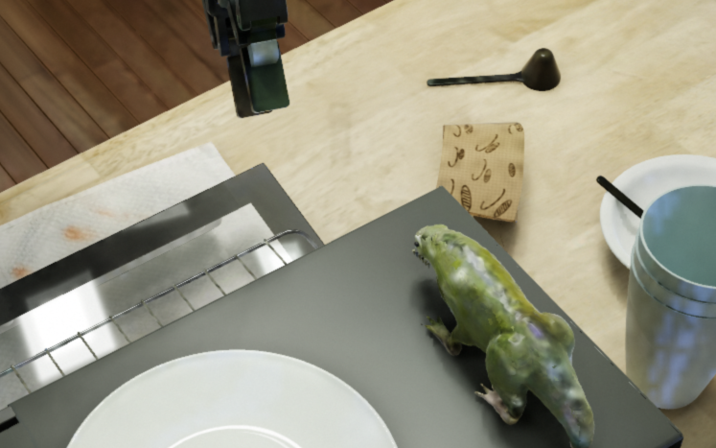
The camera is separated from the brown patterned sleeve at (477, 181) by 46 inches.
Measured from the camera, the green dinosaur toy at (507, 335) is 31 inches away.
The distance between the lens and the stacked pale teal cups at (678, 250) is 41 inches.
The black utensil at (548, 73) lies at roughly 51 inches from the camera.
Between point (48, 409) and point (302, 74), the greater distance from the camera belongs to point (302, 74).
